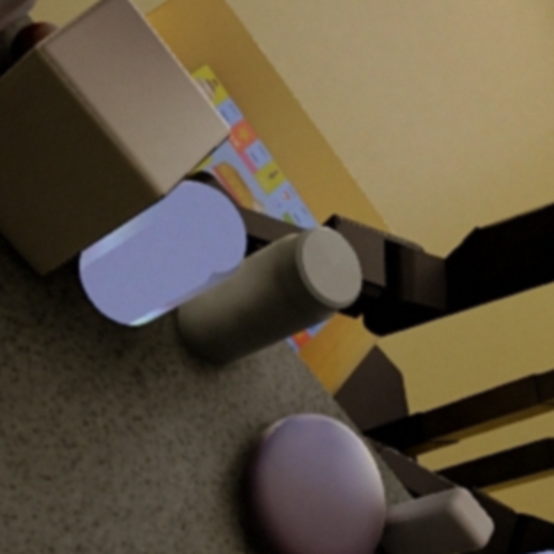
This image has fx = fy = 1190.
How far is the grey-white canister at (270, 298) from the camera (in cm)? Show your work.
Real size ≈ 8.2 cm
Opposite edges: (249, 256), (290, 337)
Size in pixels = √((290 - 249)² + (337 - 256)²) = 91 px
Distance from the camera = focal length · real size / size in pixels = 1190 · 8.2 / 91 = 107.2 cm
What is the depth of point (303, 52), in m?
2.73
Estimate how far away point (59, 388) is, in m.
1.04
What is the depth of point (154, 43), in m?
0.94
